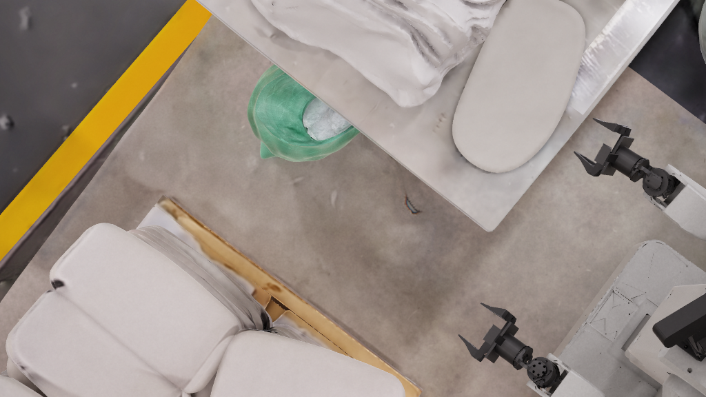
<question>camera to the point at column 359, row 307 distance pls
(Unit: m)</question>
<answer>3.94</answer>
<question>Please report the distance between the lens and the light gray oval slab near column 544, row 60. (Unit: m)</question>
<answer>3.20</answer>
<question>The point at column 674, row 240 is how far from the camera, in m?</question>
<answer>3.89</answer>
<question>Please tell me the depth of the point at column 141, row 74 as seen from the camera. (Unit: m)</question>
<answer>4.05</answer>
<question>what is the distance from camera to the point at column 422, row 275 minus the distance to the point at column 308, row 83
(Unit: m)</question>
<answer>0.68</answer>
